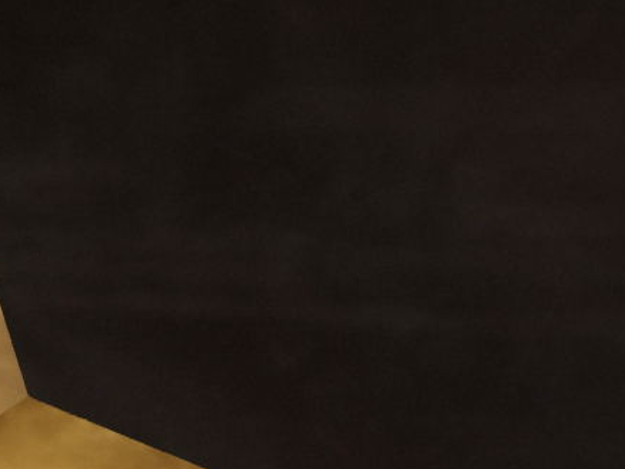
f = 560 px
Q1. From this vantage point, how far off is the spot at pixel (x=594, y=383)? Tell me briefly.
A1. I'd estimate 0.116 meters.

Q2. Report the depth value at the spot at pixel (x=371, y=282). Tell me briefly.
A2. Estimated at 0.134 meters.

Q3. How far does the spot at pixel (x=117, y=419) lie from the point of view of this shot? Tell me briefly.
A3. Around 0.201 meters.

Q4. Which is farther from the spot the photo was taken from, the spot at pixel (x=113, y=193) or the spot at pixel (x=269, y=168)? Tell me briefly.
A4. The spot at pixel (x=113, y=193) lies farther out.

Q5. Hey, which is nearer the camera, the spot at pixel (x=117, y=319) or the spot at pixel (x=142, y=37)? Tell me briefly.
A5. It's the spot at pixel (x=142, y=37).

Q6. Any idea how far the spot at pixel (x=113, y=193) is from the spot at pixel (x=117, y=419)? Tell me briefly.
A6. approx 0.091 meters

